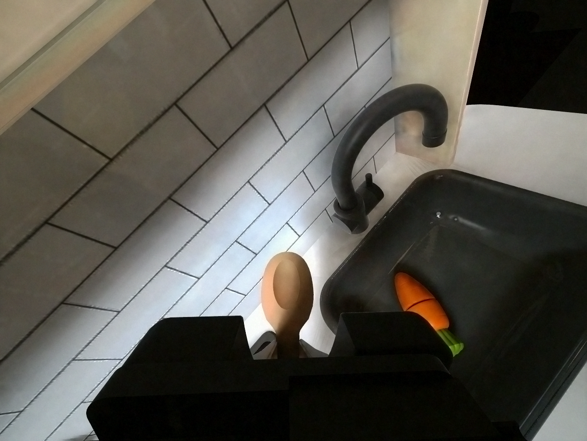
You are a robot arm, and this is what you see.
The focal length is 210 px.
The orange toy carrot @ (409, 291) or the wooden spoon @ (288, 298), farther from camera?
orange toy carrot

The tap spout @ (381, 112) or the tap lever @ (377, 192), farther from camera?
tap lever

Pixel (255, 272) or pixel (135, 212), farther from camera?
pixel (255, 272)

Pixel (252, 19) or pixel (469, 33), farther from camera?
pixel (469, 33)

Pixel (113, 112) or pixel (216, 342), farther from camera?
pixel (113, 112)

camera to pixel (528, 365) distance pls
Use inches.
6.8

